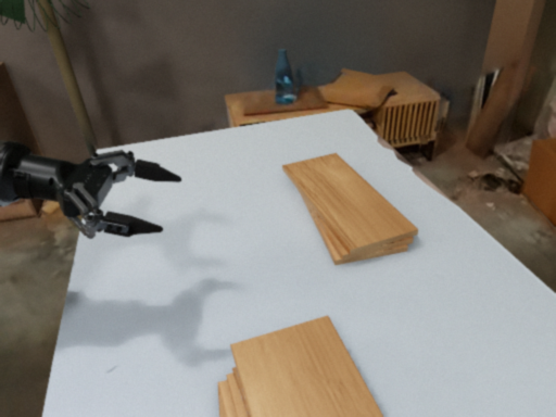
Euclidean distance the tan board at pixel <343, 255> to the blue bottle at pixel <283, 91> - 182 cm.
deeper of the green fan at pixel <62, 60> and the tan board at pixel <343, 255> - The green fan.
point <282, 93> range from camera - 235 cm.
point <42, 185> compared to the blue bottle at pixel <283, 91>, nearer - Point <42, 185>.
distance camera to point <89, 231> - 44 cm.
